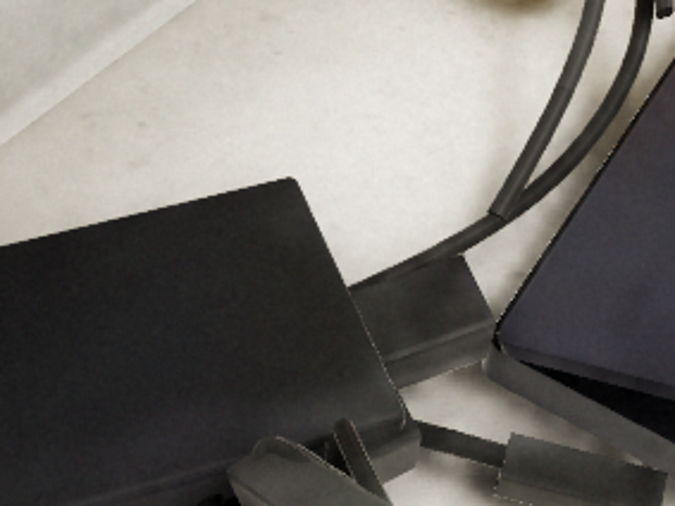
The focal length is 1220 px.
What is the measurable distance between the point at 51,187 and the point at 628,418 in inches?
6.36

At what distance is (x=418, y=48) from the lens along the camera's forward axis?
0.366m

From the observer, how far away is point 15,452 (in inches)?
9.80

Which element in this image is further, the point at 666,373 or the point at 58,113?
the point at 58,113

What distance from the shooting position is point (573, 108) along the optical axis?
35.4 cm

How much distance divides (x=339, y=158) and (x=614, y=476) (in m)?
0.121

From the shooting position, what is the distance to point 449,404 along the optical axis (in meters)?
0.292

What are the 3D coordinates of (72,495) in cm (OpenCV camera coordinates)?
(-5.4, 4.9, 24.4)

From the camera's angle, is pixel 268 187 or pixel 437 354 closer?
pixel 437 354

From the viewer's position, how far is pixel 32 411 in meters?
0.255

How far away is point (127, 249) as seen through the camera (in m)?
0.284

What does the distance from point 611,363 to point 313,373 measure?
0.064 m

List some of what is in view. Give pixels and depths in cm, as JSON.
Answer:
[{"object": "black power brick", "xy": [220, 321], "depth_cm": 27.3}]

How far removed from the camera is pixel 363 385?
26.4 centimetres

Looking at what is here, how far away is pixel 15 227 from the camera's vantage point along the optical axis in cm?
31.8

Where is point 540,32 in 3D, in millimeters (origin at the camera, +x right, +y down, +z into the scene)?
(61, -66, 373)

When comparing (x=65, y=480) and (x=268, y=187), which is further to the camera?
(x=268, y=187)

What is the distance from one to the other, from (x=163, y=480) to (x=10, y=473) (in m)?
0.032
